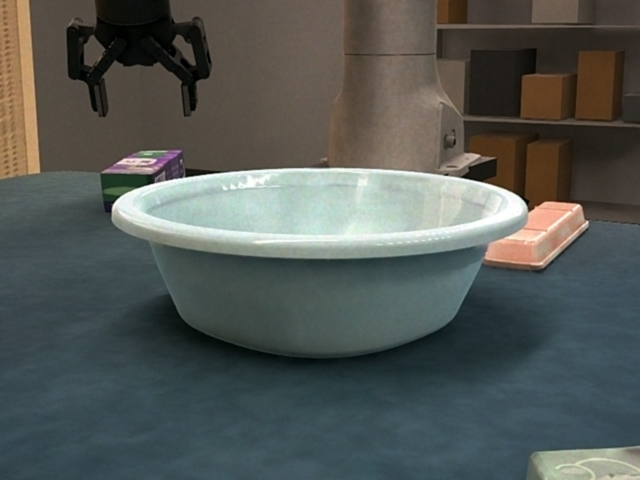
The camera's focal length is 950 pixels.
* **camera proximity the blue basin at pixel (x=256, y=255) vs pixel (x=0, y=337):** The blue basin at pixel (x=256, y=255).
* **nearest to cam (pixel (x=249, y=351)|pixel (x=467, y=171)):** Pixel (x=249, y=351).
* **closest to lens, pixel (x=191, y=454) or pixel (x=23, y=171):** Pixel (x=191, y=454).
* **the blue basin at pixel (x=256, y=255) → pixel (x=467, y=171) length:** 69.3 cm.
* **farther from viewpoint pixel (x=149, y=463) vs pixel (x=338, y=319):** Pixel (x=338, y=319).
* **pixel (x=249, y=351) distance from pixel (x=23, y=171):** 137.4 cm.
